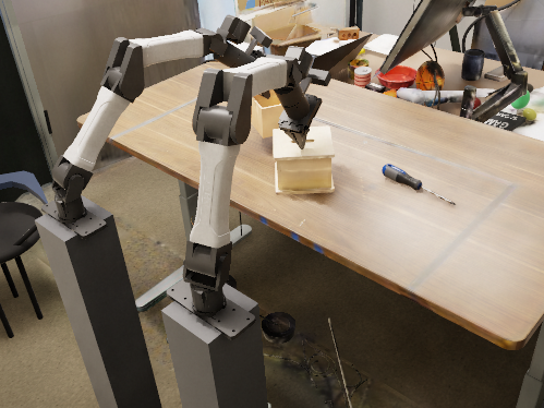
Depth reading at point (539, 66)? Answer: 9.7 feet
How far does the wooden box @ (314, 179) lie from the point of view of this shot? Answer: 5.0 feet
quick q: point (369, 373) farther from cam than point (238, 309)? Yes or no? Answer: Yes
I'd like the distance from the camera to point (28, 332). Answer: 7.8 feet
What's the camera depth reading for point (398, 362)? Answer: 7.1 feet
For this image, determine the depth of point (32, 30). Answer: 9.4 feet
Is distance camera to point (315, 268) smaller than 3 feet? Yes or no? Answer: No
